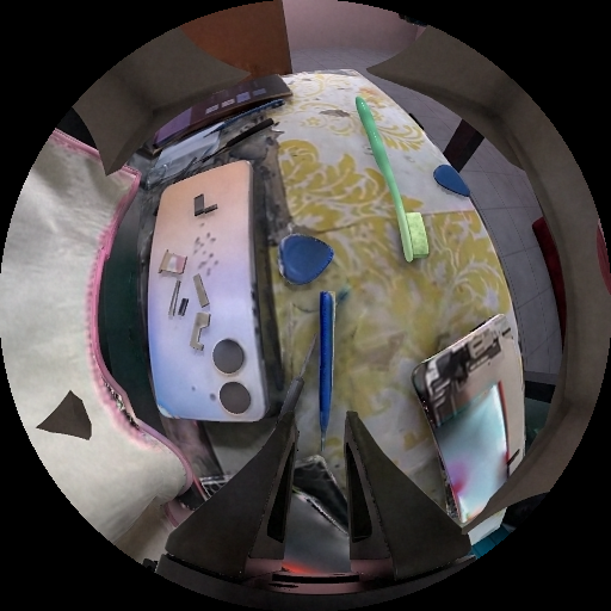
Input: Could you tell me whether the blue pick at pixel (308,259) would fit into a gap 10 millimeters wide?
Output: No.
Input: So how far away from us is the blue pick at pixel (308,259) in this picture? Give it in mm. Just the number.
Output: 116
Input: Camera-to-pastel phone at pixel (186,392) range? Give it in mm. Just the number.
Output: 99
